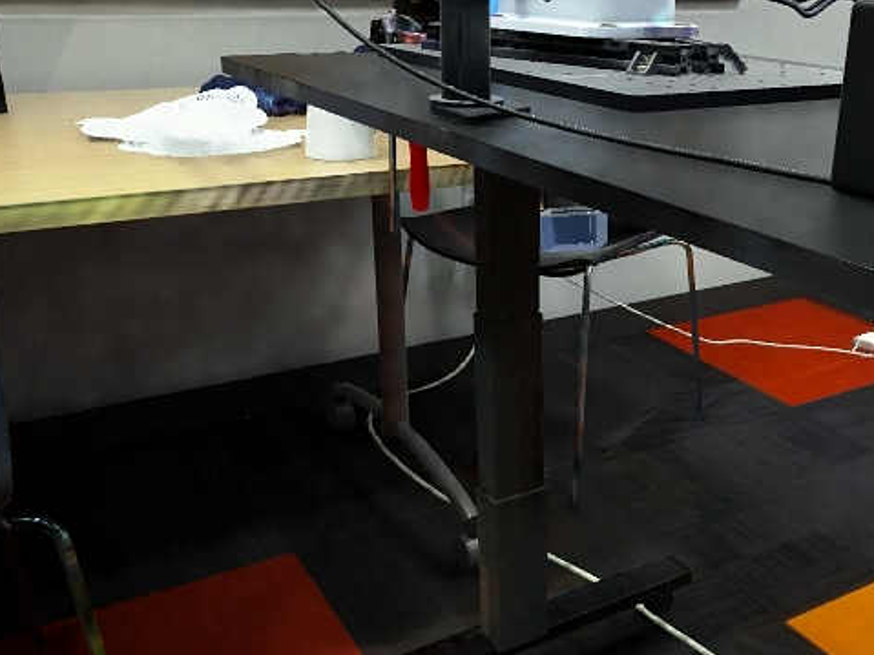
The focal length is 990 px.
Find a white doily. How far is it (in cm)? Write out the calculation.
Position in the image: (265, 141)
Edges: (126, 151), (300, 136)
Apparent size = sqrt((300 - 126)^2 + (151 - 136)^2) = 175 px
Physical size ≈ 23.9 cm
Distance = focal length * physical size / apparent size = 990 * 23.9 / 175 = 135.2 cm
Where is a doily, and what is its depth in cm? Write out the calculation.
Position in the image: (177, 123)
Edges: (98, 132), (259, 109)
Apparent size = sqrt((259 - 98)^2 + (132 - 109)^2) = 163 px
Physical size ≈ 23.4 cm
Distance = focal length * physical size / apparent size = 990 * 23.4 / 163 = 142.1 cm
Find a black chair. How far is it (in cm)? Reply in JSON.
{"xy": [624, 245], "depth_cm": 195.1}
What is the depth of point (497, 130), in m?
0.634
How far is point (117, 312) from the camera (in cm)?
205.5
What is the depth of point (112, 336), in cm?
206.5
